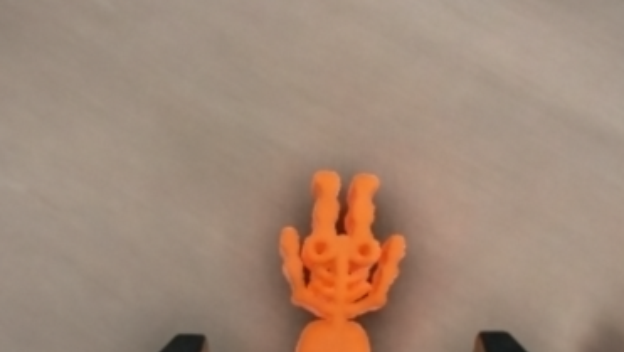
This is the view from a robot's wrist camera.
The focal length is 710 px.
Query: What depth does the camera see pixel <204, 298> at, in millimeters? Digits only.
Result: 122
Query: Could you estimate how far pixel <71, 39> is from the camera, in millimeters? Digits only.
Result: 137
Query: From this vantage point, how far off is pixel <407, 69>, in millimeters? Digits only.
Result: 134
